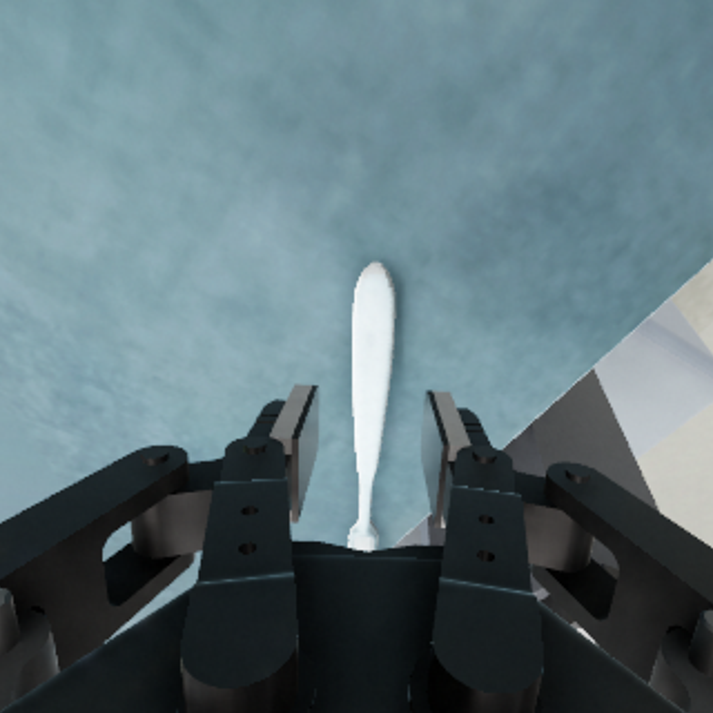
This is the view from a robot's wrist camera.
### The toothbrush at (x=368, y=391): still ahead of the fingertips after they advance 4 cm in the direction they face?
yep

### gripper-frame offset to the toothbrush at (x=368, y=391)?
0.2 cm left, then 1.4 cm down, then 6.5 cm forward

